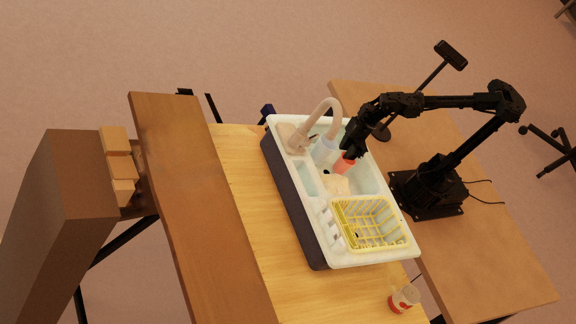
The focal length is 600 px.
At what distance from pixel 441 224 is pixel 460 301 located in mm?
228

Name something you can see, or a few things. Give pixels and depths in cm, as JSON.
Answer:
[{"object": "yellow dish rack", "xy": [344, 233], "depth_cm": 124.0}, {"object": "container", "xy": [400, 300], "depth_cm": 127.7}]

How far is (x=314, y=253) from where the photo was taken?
1232 mm

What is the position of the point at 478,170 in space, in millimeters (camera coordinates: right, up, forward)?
(598, -26, 1878)

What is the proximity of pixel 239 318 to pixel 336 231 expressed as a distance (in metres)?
0.299

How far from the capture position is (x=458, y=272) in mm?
1529

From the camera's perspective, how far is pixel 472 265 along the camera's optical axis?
1573 millimetres

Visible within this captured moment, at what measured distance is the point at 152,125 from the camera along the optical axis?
3.827ft

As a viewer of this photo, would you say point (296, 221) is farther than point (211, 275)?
Yes

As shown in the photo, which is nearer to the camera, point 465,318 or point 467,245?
point 465,318

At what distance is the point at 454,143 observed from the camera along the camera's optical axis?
189.8 cm

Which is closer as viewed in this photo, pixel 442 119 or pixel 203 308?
pixel 203 308

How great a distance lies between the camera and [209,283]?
1.018m

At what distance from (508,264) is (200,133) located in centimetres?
96.2

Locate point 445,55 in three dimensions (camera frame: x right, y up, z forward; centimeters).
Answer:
(38.4, 25.9, 145.8)

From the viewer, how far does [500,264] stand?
1638 mm

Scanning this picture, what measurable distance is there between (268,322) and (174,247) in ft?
0.673

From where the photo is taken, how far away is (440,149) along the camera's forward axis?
183.5 cm
